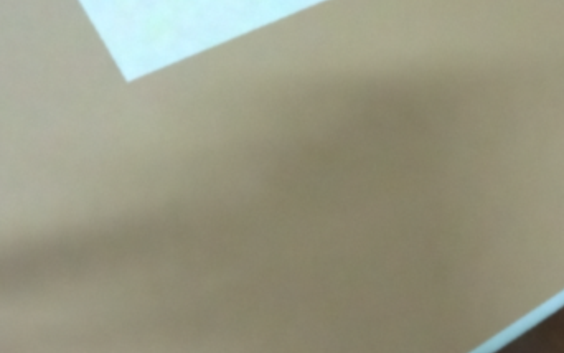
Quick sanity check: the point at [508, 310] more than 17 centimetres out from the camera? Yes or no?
No.
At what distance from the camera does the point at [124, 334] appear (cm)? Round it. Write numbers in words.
Nine centimetres.
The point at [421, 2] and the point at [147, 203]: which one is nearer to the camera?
The point at [147, 203].
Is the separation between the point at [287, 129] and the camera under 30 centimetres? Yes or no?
Yes.
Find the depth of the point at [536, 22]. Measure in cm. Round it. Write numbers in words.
Twelve centimetres.
